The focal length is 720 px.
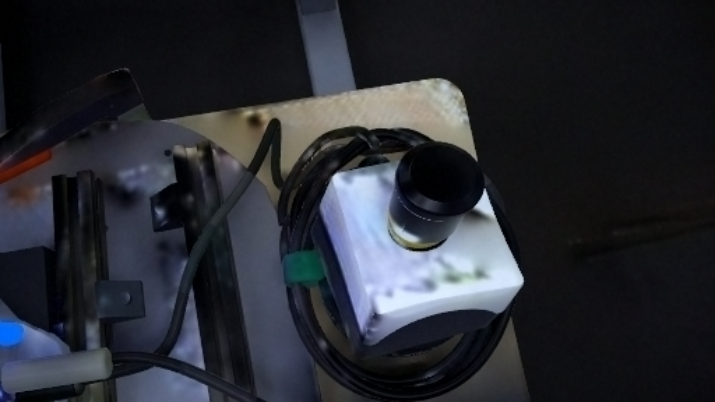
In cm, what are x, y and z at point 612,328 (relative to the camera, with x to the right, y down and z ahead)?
(41.2, 20.7, 117.0)

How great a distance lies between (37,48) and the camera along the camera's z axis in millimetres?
1312

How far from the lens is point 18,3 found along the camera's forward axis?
4.394 feet

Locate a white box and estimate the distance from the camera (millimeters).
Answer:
(423, 214), 291 millimeters

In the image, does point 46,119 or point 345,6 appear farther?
point 345,6

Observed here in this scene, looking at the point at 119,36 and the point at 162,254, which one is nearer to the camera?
the point at 162,254

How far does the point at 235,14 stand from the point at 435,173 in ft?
3.686

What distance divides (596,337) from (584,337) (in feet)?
0.067

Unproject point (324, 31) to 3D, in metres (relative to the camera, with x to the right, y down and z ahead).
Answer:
(-0.055, -0.282, 1.205)

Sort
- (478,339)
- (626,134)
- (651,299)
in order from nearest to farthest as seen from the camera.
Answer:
(478,339) < (651,299) < (626,134)

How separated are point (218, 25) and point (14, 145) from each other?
964mm

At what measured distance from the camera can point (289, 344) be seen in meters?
0.399

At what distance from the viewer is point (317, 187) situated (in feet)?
1.298

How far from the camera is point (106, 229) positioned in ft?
1.370

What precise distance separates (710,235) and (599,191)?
0.636 feet

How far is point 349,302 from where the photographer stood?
34.5 cm

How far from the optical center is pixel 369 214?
33.5 centimetres

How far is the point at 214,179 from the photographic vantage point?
0.405 meters
